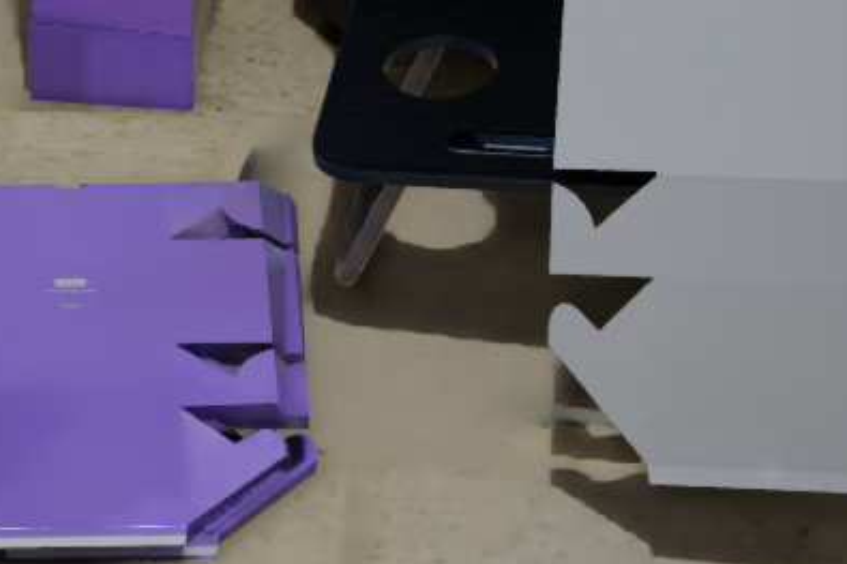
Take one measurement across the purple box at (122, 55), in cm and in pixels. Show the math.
Real span ≈ 14.5 cm
Opposite edges: (30, 55), (201, 55)
Span in the image = 201 - 30 = 171 px
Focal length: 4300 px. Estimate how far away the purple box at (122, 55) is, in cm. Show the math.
Depth = focal length · real span / span in the image = 4300 · 14.5 / 171 = 364.6 cm
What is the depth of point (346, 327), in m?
3.406
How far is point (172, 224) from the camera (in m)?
3.455
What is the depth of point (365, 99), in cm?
333.0
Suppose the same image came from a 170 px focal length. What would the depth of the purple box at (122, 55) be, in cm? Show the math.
Depth = focal length · real span / span in the image = 170 · 14.5 / 171 = 14.4 cm
